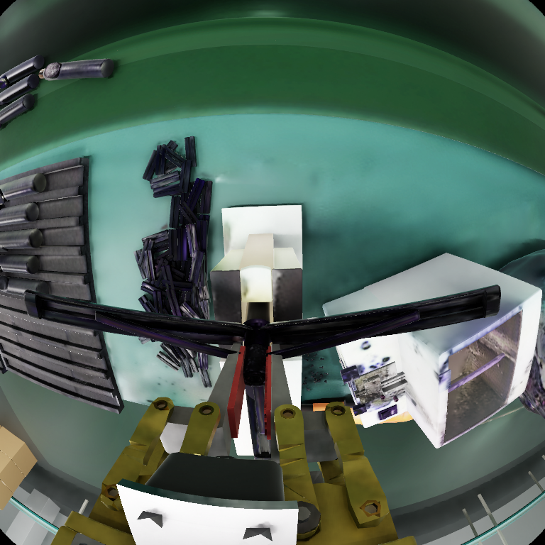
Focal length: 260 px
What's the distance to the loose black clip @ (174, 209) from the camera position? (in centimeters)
25 centimetres
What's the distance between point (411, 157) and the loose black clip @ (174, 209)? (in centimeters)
27 centimetres
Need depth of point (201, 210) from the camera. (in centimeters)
25 centimetres
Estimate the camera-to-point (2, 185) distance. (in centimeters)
21 centimetres
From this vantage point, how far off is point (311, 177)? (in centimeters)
25 centimetres
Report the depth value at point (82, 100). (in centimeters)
22 centimetres
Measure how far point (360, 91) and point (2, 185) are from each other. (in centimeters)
50 centimetres
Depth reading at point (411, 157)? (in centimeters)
24 centimetres
